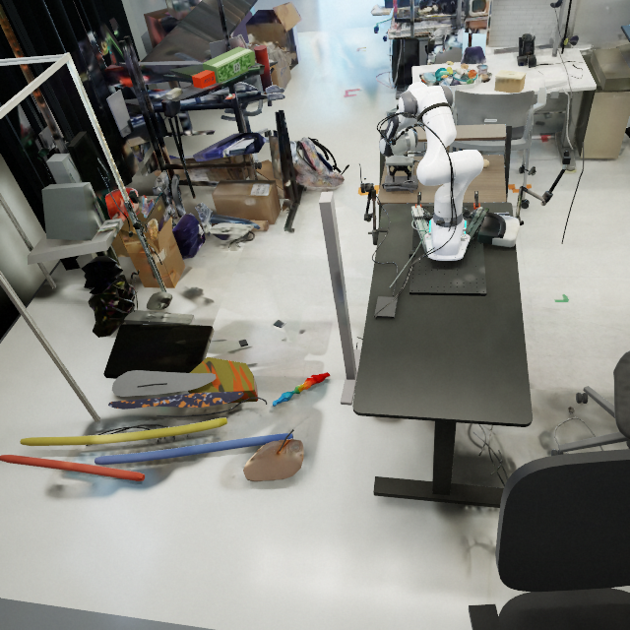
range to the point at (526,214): 3.77 metres.
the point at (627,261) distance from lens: 3.32 metres.
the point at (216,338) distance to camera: 3.31 metres.
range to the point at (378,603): 2.16 metres.
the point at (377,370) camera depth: 2.00 metres.
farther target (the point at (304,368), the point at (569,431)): The point at (304,368).
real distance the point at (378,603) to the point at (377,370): 0.93 metres.
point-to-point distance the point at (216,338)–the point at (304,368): 0.61 metres.
